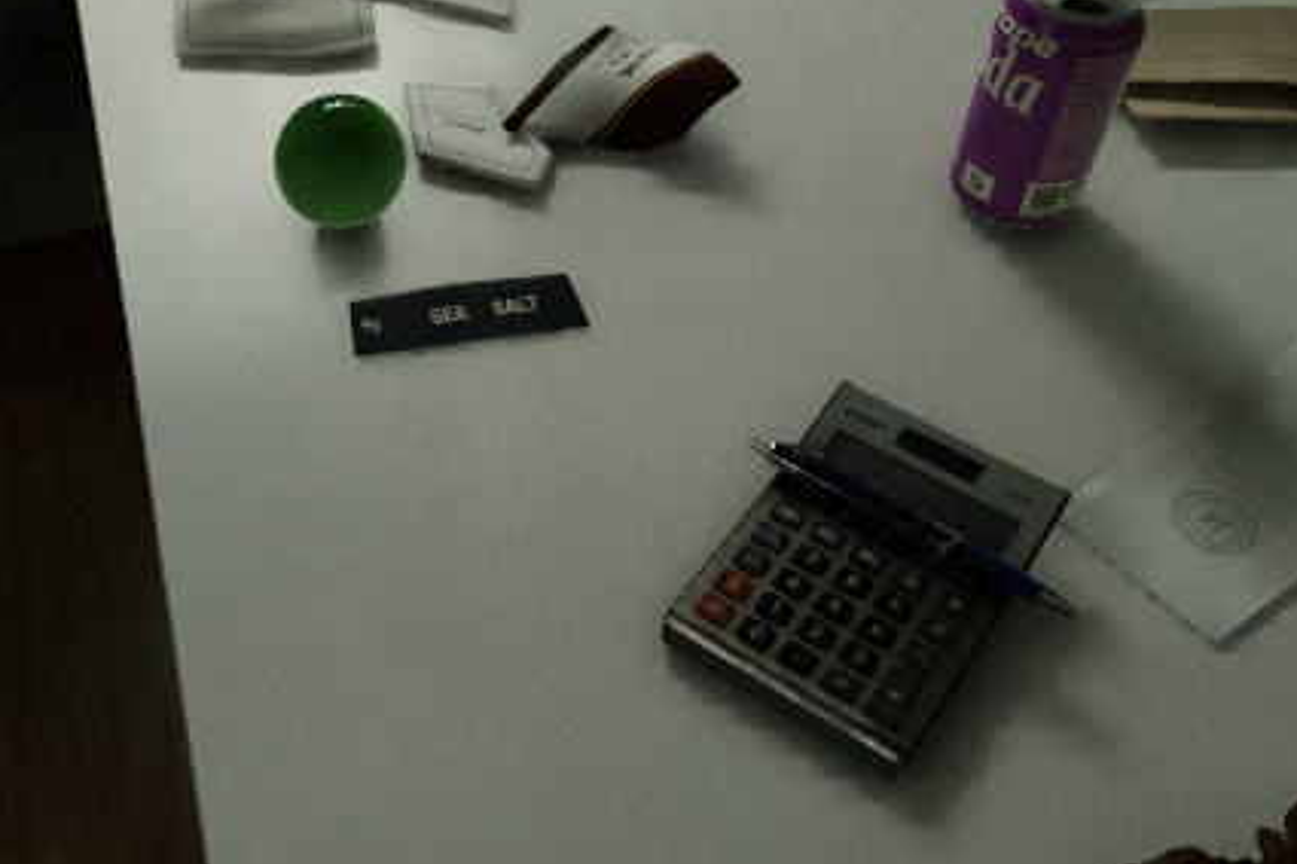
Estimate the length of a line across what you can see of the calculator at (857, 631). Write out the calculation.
Actual span ≈ 10.2 cm
Edge pixels: (717, 546), (954, 691)
Span in pixels = √((954 - 717)² + (691 - 546)²) = 278 px
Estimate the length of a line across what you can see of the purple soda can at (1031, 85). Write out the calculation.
Actual span ≈ 6.5 cm
Edge pixels: (979, 68), (1113, 113)
Span in pixels = √((1113 - 979)² + (113 - 68)²) = 141 px
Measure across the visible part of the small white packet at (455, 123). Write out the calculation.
Actual span ≈ 7.3 cm
Edge pixels: (409, 112), (539, 144)
Span in pixels = √((539 - 409)² + (144 - 112)²) = 134 px
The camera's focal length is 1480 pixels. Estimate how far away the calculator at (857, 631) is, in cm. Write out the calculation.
Depth = focal length × actual span / span in pixels = 1480 × 10.2 / 278 = 54.3 cm
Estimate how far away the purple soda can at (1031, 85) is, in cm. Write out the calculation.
Depth = focal length × actual span / span in pixels = 1480 × 6.5 / 141 = 68.2 cm
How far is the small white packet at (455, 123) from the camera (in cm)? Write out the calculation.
Depth = focal length × actual span / span in pixels = 1480 × 7.3 / 134 = 80.6 cm
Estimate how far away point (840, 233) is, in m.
0.741
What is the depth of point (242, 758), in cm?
52.8
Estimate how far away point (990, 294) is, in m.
0.711
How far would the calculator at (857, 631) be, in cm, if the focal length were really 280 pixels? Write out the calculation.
Depth = focal length × actual span / span in pixels = 280 × 10.2 / 278 = 10.3 cm
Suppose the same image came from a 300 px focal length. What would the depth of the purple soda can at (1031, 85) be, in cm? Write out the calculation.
Depth = focal length × actual span / span in pixels = 300 × 6.5 / 141 = 13.8 cm
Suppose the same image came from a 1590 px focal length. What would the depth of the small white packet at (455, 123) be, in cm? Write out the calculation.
Depth = focal length × actual span / span in pixels = 1590 × 7.3 / 134 = 86.6 cm
